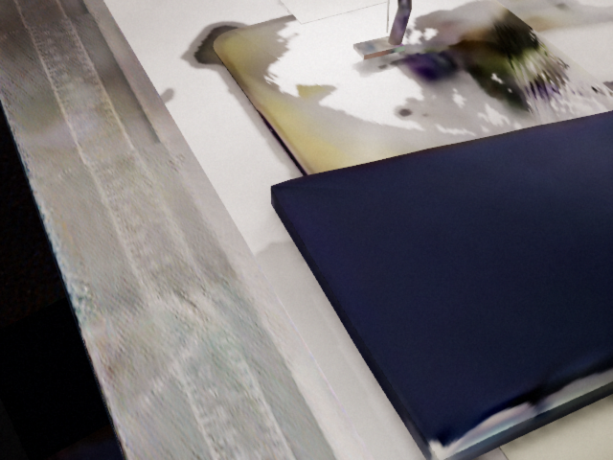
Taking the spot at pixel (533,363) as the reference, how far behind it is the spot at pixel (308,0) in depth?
By about 8.9 inches.
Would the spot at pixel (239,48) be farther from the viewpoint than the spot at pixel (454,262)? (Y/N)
Y
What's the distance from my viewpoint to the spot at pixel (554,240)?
That's 14.8 inches.
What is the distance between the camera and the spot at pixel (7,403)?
Somewhere near 41.8 inches.
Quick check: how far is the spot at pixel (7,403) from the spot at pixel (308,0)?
The distance is about 28.4 inches.
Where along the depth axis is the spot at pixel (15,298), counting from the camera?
37.1 inches from the camera.
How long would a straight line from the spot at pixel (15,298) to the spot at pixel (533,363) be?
Estimated: 28.9 inches.
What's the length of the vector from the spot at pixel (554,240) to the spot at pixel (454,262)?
1.8 inches or so.
